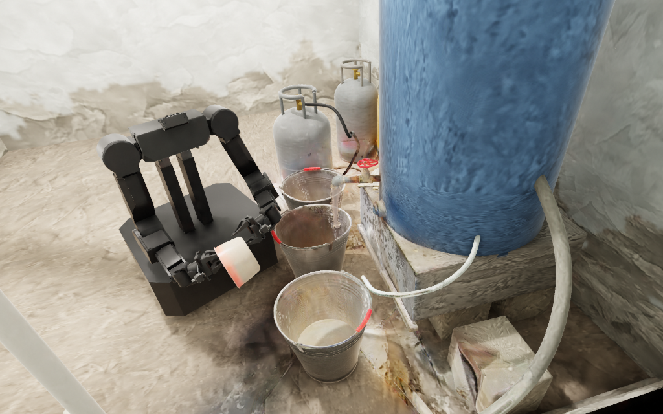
- Can you tell if the grey metal bucket located at (330, 297) is more than 99 cm away from the camera?
- yes
- How much distance separates the camera from the white hose located at (469, 260), in cm?
- approx. 111 cm
- Has point (281, 395) got more than 70 cm of space between it and the camera?
- yes
